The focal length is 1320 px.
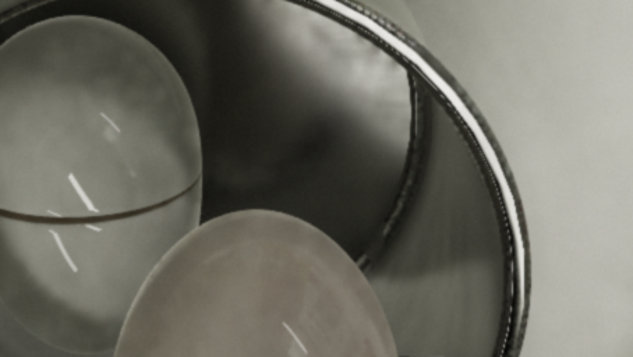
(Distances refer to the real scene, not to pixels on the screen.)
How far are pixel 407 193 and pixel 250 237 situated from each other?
0.092 meters

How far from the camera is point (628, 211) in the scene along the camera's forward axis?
0.832 ft

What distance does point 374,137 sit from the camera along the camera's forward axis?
9.56 inches

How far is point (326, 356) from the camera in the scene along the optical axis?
0.155 meters

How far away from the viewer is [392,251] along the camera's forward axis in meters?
0.246

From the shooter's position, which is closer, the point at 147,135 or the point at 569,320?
the point at 147,135

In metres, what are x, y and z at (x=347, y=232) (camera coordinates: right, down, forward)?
(0.006, 0.010, 0.250)

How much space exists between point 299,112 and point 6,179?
61 mm

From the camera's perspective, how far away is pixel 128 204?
20.2 cm

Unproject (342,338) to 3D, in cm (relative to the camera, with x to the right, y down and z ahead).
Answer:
(0.3, 1.9, 15.7)

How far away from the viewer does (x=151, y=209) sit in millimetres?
206

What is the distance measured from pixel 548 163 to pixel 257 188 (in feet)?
0.178

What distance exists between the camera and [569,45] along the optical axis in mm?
239

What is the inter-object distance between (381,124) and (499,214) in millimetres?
70

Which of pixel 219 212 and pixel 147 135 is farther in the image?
pixel 219 212

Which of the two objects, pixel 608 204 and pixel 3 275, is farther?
pixel 608 204

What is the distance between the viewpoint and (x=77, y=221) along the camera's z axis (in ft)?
0.663
